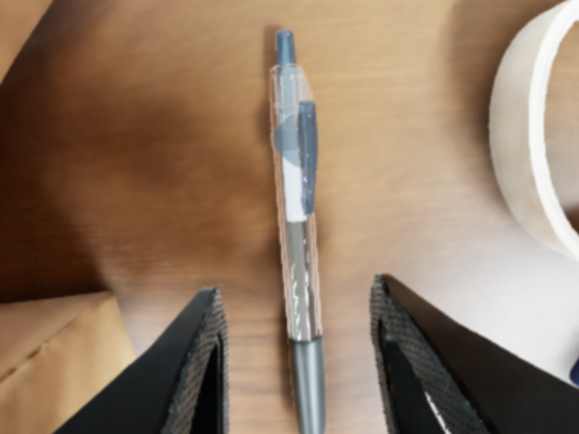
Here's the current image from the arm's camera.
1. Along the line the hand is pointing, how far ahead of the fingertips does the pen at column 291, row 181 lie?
0.02 meters
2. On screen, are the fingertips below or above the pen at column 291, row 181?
below
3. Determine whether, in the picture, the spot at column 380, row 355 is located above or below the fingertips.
below
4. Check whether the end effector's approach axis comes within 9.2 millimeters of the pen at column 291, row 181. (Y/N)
N
